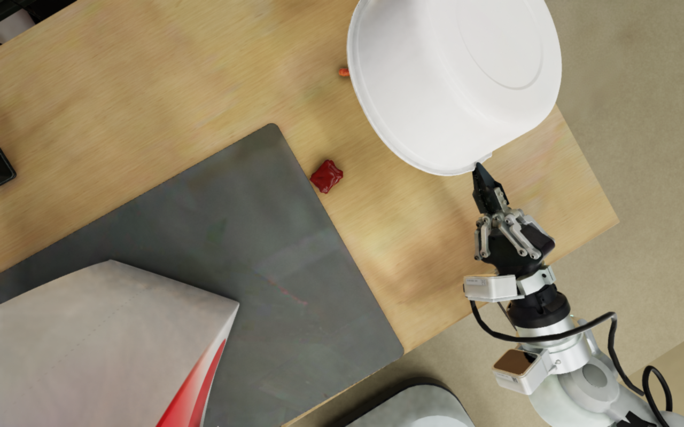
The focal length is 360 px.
Weighing the sauce sachet near column 325, row 173 against the spot at column 168, row 382 for camera distance, the nearer is the spot at column 168, row 382.
From where the picture was taken, the spot at column 472, row 129 is about 32.3 centimetres away.
Measured in 3D, the distance from the spot at column 168, row 382 to the sauce sachet near column 325, row 173 is 30.7 centimetres.
How much farther the spot at column 479, row 287 is than the spot at column 512, row 103 from the camera: 6.6 centimetres.
Along the camera's viewing axis, the spot at column 580, row 239 is 54.8 centimetres out.
